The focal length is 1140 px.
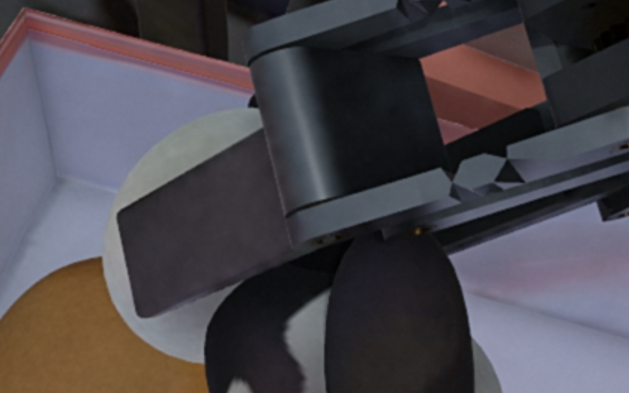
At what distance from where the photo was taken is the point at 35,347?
1.364ft

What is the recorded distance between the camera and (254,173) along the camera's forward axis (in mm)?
194

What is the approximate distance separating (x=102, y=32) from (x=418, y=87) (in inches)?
11.41

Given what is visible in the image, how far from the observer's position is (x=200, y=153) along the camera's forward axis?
0.226 m

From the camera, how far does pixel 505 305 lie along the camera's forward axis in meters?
0.517

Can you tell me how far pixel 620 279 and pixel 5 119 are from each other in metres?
0.260

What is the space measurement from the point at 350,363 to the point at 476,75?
0.384 metres

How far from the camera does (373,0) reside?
0.155 metres

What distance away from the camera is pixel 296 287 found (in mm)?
212

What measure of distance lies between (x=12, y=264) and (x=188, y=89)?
0.119 m

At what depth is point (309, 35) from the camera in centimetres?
15.7

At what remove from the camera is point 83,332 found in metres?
0.414

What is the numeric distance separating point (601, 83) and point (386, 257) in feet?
0.190

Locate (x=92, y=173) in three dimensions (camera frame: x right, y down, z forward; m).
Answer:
(-0.099, -0.011, 0.527)

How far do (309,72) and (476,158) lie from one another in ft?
0.089

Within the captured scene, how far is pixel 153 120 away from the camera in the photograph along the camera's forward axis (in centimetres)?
48.0

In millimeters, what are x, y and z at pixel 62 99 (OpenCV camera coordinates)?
(-105, -41, 487)

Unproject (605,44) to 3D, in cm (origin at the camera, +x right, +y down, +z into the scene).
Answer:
(4.2, -2.2, 15.9)
